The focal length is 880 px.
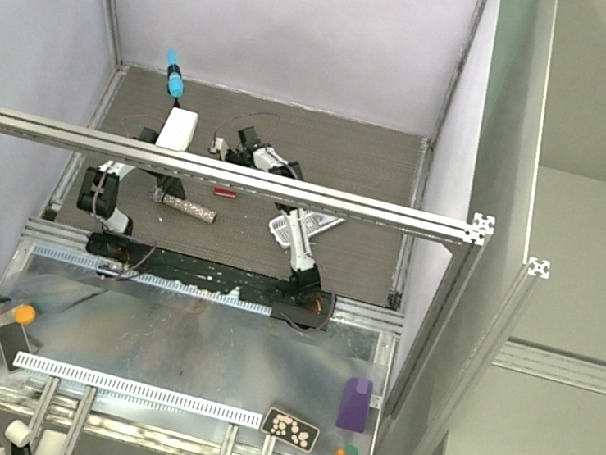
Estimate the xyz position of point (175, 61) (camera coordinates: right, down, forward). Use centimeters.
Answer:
(-42.2, -54.6, 288.6)

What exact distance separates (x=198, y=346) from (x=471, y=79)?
111.9 centimetres

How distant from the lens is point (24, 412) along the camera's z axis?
8.207 feet

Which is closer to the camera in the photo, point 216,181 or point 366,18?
point 216,181

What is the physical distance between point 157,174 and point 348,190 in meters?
0.67

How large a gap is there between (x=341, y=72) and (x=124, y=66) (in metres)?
0.82

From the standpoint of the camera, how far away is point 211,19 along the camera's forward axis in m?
2.96

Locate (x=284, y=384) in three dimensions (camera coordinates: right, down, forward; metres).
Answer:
(-0.053, 0.461, 2.605)

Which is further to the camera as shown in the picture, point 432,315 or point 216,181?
point 432,315

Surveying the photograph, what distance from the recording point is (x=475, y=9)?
2.60 meters

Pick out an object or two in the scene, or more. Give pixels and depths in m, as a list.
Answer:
- glittery cylinder [199,211]: 2.855 m

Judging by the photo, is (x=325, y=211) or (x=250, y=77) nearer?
(x=325, y=211)

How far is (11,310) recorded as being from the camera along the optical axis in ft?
8.72

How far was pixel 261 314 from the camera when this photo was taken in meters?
2.72

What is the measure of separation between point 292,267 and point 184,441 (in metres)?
0.59

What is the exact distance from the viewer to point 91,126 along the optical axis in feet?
10.20

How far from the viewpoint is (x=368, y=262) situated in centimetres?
285.2

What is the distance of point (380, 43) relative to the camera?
2.86 metres
